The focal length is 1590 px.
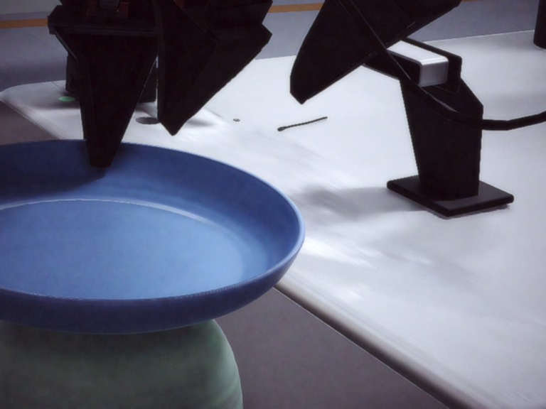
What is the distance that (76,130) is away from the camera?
3.867 feet

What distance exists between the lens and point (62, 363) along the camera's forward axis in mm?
715

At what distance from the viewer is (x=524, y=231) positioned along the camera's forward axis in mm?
1045

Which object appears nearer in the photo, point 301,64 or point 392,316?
point 301,64

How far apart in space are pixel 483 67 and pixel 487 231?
0.417 meters

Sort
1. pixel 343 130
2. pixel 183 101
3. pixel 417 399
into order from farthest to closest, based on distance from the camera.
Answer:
pixel 343 130, pixel 417 399, pixel 183 101

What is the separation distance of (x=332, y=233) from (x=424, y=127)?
0.109 metres

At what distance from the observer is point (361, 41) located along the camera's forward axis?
67.3 cm

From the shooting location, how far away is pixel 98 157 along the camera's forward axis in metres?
0.835

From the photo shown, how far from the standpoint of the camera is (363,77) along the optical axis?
53.96 inches

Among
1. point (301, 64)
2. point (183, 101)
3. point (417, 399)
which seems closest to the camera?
point (183, 101)

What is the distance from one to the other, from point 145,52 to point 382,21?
0.650 feet

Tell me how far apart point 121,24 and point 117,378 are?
0.193m

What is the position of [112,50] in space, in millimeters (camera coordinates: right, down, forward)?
(-83, -80, 826)

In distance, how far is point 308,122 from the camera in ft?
4.046

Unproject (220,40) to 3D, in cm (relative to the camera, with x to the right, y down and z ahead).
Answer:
(-1.9, -5.9, 56.9)

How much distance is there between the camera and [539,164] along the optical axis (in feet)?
3.873

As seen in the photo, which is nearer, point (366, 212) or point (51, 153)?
point (51, 153)

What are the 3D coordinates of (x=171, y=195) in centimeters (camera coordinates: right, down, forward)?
(-5.3, -0.5, 83.0)

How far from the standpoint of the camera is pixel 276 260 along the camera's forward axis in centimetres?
75.7

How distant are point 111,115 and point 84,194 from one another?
0.143 feet

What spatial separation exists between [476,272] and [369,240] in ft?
0.250

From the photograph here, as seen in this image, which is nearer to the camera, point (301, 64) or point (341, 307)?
point (301, 64)
